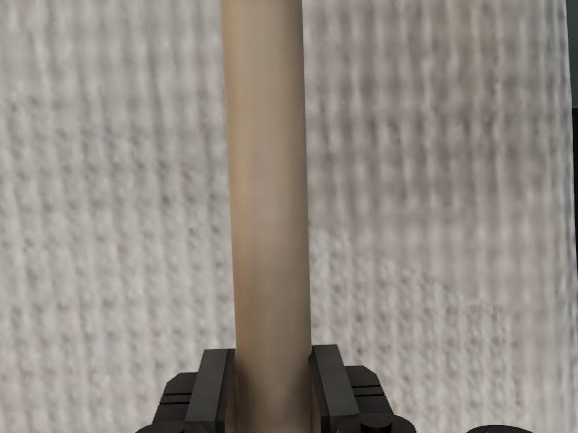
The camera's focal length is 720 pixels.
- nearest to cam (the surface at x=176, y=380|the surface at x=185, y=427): the surface at x=185, y=427
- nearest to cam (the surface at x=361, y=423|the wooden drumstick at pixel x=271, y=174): the surface at x=361, y=423
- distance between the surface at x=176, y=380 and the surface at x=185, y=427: 32 mm
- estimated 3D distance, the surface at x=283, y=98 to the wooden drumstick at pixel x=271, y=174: 14 mm
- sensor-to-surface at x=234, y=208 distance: 139 mm
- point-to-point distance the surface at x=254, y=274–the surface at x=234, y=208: 13 mm
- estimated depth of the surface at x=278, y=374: 141 mm
